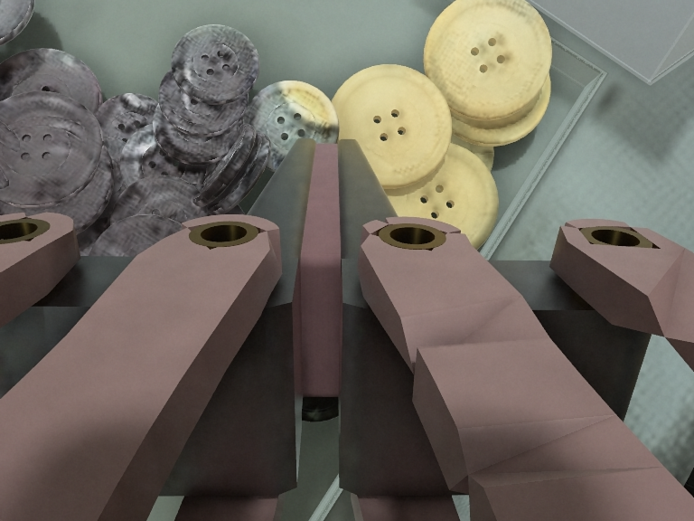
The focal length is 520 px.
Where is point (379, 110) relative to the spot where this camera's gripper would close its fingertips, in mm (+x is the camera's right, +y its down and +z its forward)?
(12, -21, 13)

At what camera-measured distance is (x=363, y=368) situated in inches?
1.82

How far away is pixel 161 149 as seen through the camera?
0.12m

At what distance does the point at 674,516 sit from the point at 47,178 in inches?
4.88

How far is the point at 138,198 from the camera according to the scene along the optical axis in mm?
113

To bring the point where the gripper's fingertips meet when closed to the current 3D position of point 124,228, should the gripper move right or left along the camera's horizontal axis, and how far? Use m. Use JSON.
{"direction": "left", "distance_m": 0.043}

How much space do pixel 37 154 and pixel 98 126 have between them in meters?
0.01

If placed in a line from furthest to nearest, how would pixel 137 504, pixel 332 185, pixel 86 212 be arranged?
pixel 86 212
pixel 332 185
pixel 137 504

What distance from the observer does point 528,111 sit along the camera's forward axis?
0.414 ft

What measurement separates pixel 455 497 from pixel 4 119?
0.441ft

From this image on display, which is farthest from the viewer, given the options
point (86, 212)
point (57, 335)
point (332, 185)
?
point (86, 212)

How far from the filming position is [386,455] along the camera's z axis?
5.1 centimetres

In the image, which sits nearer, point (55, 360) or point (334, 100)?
point (55, 360)

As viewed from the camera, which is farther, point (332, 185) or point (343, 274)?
point (332, 185)

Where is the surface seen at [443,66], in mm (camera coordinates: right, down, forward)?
(23, -46, 123)

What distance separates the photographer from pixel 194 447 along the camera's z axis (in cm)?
5.0

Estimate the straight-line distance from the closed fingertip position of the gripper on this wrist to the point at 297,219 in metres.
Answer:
0.05

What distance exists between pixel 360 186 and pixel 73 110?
0.257 feet

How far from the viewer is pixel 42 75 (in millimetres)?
126

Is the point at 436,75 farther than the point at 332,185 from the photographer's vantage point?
Yes

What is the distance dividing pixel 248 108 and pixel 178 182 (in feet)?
0.07

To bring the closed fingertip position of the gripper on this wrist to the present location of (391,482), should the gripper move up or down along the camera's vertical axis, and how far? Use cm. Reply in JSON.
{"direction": "down", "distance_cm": 3.7}

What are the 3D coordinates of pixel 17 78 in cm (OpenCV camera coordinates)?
(-8.0, -4.4, 12.6)

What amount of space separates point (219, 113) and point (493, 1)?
0.07 meters

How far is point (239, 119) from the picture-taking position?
11.7cm

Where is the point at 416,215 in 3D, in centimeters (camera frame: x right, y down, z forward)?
(1.7, -1.1, 12.4)

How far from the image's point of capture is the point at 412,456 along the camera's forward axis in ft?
0.17
